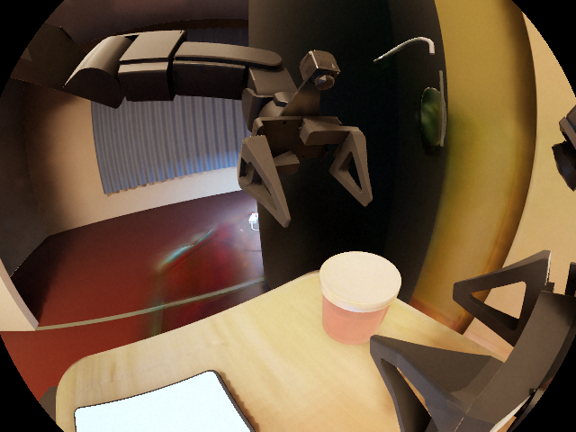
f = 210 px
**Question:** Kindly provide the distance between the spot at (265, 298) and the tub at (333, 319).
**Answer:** 3.8 inches

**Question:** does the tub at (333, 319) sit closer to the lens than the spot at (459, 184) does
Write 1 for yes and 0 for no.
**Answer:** 1

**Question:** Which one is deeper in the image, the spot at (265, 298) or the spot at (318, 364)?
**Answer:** The spot at (265, 298)

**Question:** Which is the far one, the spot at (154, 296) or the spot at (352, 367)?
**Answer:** The spot at (154, 296)

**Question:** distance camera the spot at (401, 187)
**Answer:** 13.2 inches

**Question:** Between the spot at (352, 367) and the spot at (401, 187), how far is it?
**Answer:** 11.7 inches

